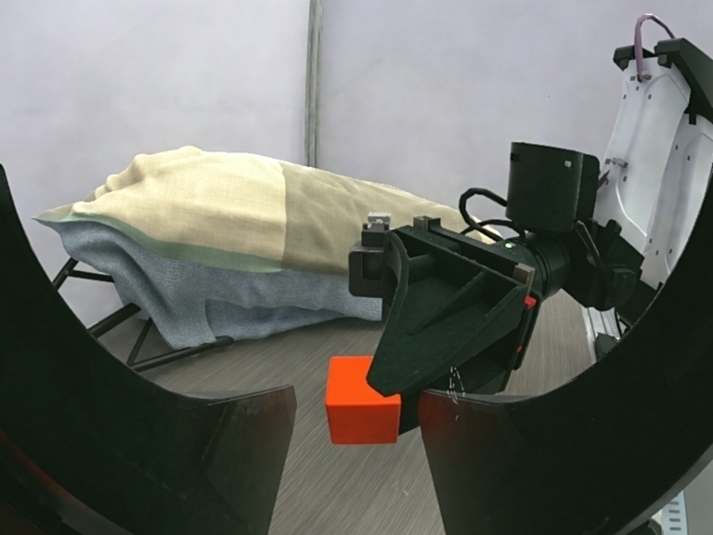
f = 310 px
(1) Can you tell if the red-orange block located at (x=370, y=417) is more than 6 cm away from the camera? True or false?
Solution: True.
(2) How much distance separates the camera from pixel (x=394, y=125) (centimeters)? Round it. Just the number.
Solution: 68
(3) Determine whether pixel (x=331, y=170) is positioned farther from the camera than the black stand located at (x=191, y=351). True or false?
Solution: True.
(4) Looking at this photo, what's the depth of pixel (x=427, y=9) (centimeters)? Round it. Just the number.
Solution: 53
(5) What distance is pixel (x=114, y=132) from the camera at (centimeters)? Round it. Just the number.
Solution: 38
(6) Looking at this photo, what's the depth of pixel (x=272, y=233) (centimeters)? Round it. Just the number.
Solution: 30
